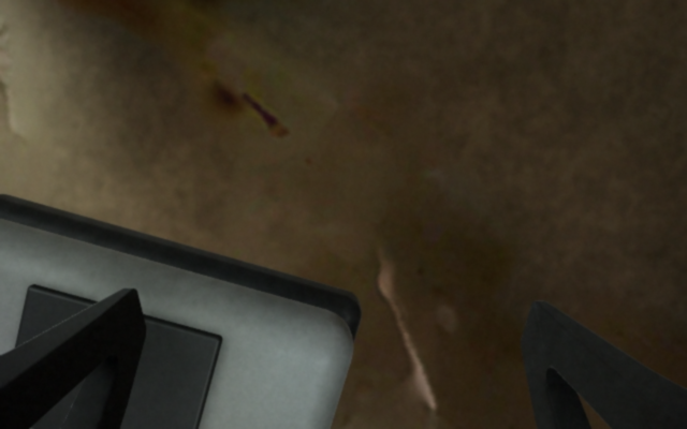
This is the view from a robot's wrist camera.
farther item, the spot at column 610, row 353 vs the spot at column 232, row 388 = spot at column 232, row 388
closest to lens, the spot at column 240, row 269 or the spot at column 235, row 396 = spot at column 235, row 396
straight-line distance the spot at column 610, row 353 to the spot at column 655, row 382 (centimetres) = 1
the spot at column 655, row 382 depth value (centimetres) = 8
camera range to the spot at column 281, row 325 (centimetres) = 52
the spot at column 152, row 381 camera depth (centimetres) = 51
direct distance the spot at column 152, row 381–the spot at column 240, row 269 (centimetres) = 16
